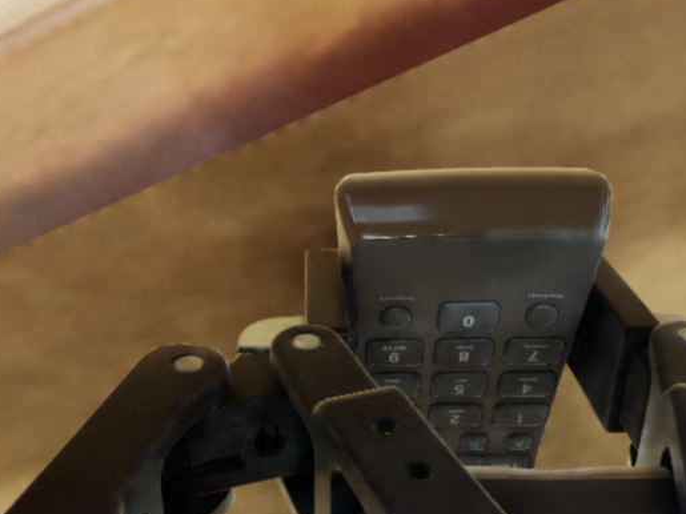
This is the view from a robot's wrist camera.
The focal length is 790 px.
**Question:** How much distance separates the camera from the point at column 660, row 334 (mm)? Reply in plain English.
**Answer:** The estimated depth of the point at column 660, row 334 from the camera is 127 mm.

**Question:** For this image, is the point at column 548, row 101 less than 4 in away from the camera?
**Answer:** Nope.

